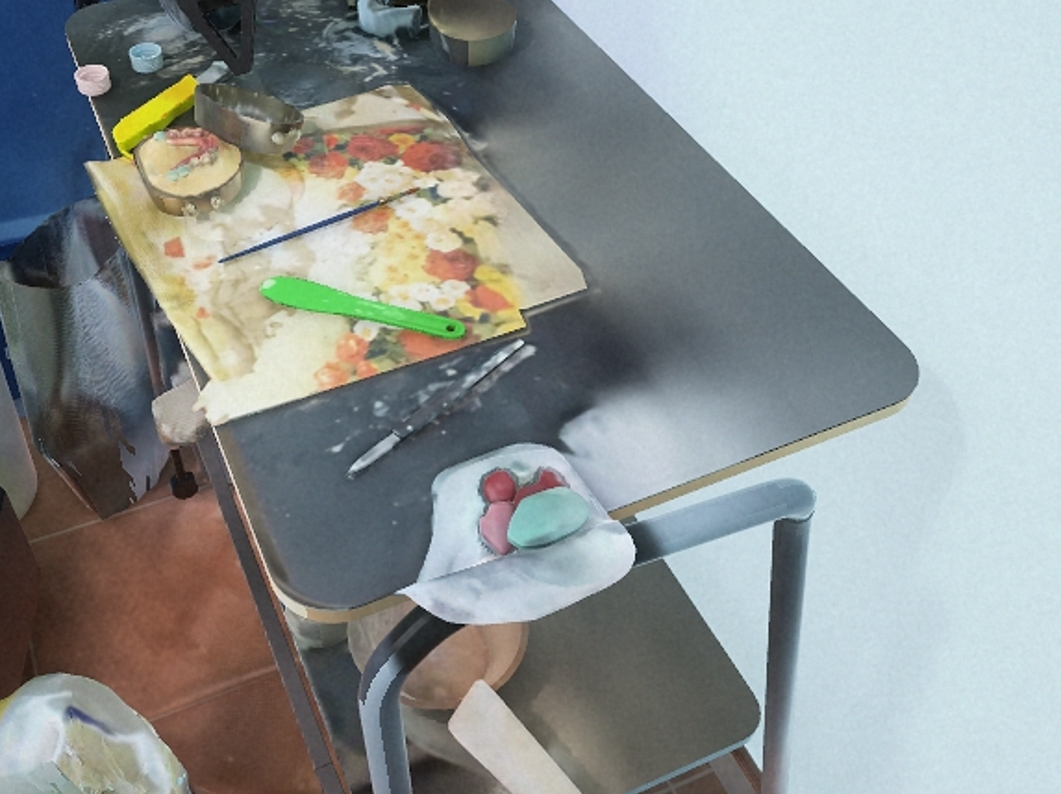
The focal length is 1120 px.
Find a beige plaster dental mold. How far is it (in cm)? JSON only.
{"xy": [189, 186], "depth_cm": 94.0}
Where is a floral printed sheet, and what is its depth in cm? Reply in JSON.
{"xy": [345, 165], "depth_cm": 100.7}
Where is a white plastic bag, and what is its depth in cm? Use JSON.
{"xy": [467, 587], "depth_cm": 66.3}
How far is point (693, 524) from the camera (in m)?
0.723
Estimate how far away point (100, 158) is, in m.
1.702
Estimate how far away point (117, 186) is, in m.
0.980
